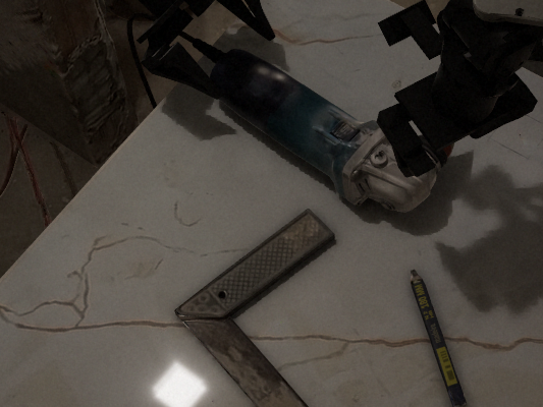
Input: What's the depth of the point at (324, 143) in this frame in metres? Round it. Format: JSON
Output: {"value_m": 1.3}
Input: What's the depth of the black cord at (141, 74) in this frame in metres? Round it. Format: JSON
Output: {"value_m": 1.7}
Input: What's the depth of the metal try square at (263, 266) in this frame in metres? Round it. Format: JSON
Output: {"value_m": 1.3}
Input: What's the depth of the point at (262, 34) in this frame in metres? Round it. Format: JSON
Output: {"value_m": 1.4}
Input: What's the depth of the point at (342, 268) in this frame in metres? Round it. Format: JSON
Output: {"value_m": 1.3}
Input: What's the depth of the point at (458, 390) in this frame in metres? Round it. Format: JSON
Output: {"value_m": 1.2}
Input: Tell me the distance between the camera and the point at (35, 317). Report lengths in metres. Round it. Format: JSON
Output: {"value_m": 1.3}
